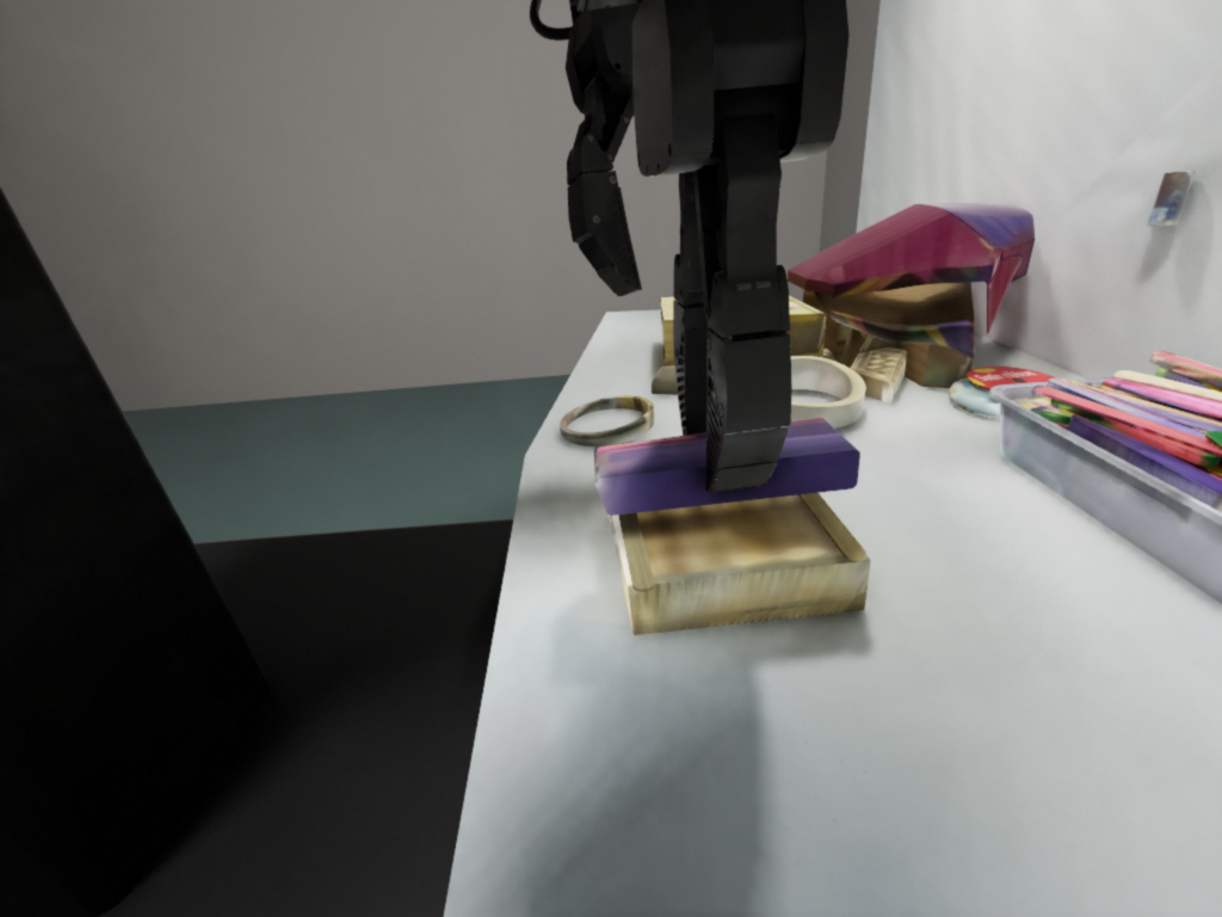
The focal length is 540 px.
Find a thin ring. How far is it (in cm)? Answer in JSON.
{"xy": [618, 435], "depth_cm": 42.6}
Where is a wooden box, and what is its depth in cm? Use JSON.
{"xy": [740, 561], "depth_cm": 24.2}
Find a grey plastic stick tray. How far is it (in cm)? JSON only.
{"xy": [1161, 529], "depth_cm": 25.2}
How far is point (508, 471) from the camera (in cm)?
140.4
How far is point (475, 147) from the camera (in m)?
1.753
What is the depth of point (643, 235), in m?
1.861
